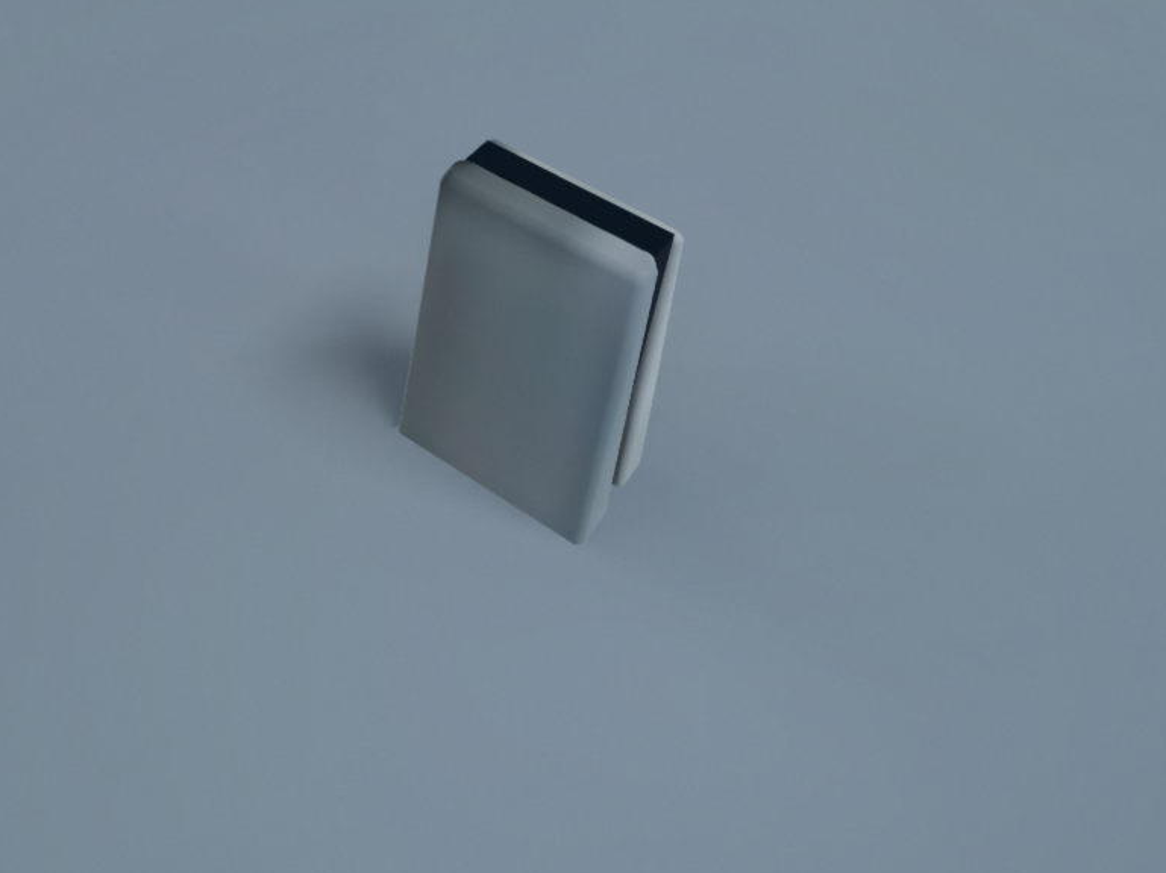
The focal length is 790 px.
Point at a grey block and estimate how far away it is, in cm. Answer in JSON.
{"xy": [575, 408], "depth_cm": 12.1}
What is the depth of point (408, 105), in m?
0.208
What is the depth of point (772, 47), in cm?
23.1
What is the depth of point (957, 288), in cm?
18.6
